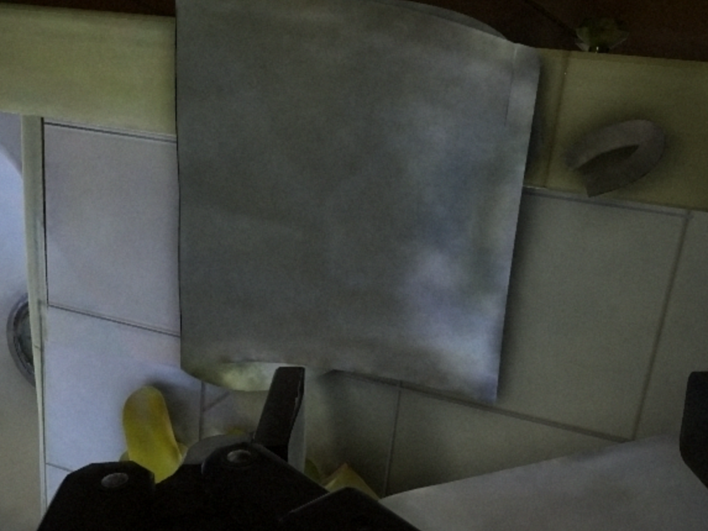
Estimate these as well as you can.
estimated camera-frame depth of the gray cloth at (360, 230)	30.7 centimeters
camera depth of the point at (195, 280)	34.8 centimeters
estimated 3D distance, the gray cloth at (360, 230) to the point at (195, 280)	9.6 centimeters
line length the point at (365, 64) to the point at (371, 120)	2.3 centimeters
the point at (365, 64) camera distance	28.1 centimeters
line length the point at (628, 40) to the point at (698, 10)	10.5 centimeters
